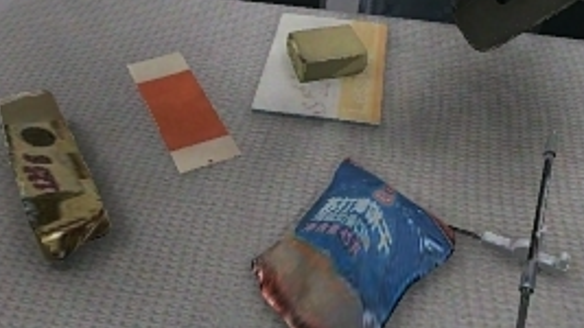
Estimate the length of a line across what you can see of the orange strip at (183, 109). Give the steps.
Real span ≈ 7.0 cm
Edges: (155, 124), (207, 98)
Apparent span = sqrt((207 - 155)^2 + (124 - 98)^2) = 58 px
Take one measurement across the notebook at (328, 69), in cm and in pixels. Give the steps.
Real span ≈ 14.5 cm
Edges: (267, 62), (382, 76)
Apparent span = sqrt((382 - 267)^2 + (76 - 62)^2) = 116 px
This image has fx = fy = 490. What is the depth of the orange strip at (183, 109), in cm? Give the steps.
Distance = focal length * real span / apparent span = 490 * 7.0 / 58 = 59.1 cm
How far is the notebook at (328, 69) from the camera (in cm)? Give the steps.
Distance = focal length * real span / apparent span = 490 * 14.5 / 116 = 61.2 cm
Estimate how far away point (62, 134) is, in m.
0.471
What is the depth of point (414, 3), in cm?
82.4
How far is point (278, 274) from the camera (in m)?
0.415
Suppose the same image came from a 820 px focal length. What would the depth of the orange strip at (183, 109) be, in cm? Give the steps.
Distance = focal length * real span / apparent span = 820 * 7.0 / 58 = 99.0 cm
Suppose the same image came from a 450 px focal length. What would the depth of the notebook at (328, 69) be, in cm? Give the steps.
Distance = focal length * real span / apparent span = 450 * 14.5 / 116 = 56.2 cm
